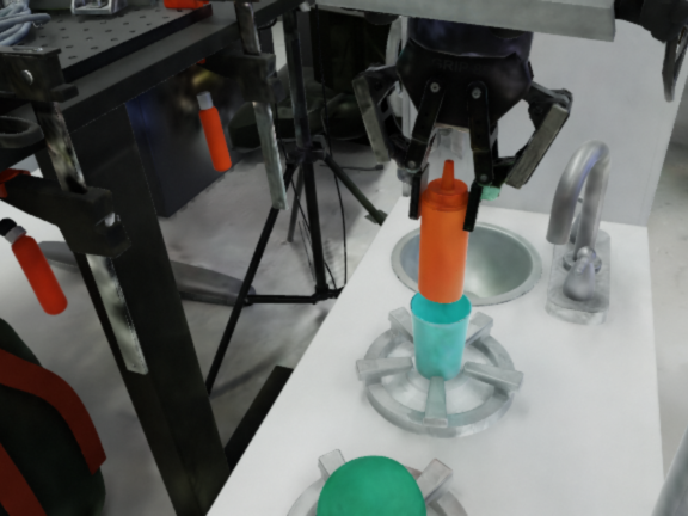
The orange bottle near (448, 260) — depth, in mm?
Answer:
430 mm.
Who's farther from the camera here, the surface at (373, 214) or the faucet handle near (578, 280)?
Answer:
The surface at (373, 214).
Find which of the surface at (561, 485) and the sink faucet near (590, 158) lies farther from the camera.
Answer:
The sink faucet near (590, 158).
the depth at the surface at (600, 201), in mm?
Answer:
567 mm.
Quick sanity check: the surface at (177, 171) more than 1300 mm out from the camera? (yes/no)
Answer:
Yes.
